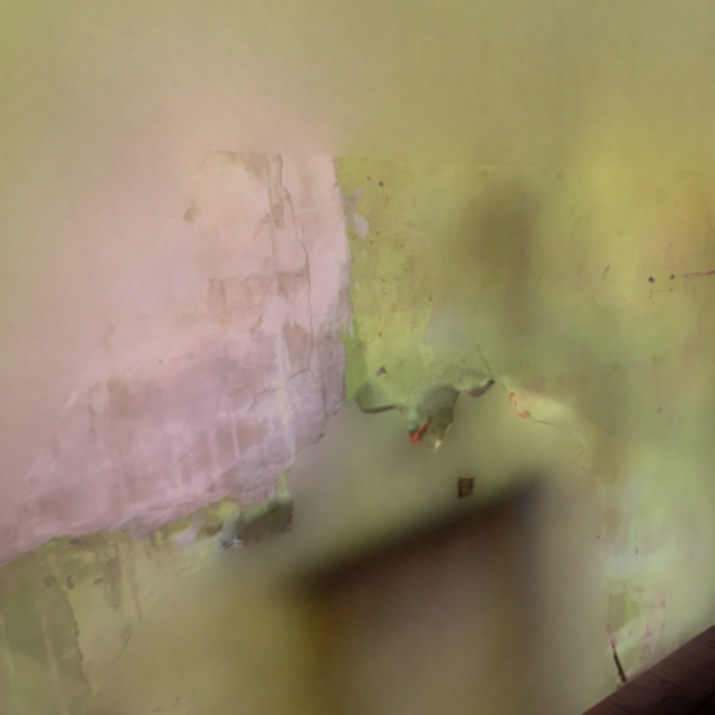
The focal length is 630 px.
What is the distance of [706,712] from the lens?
1.48 meters

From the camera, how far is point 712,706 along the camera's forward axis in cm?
149.2
